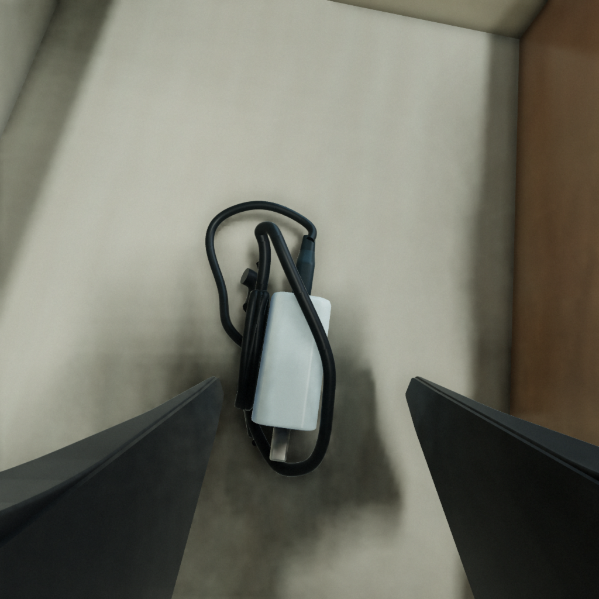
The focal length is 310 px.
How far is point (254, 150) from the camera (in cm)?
16.6
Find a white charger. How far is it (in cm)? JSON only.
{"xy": [282, 390], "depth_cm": 10.6}
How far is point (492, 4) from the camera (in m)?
0.177
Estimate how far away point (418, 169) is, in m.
0.169
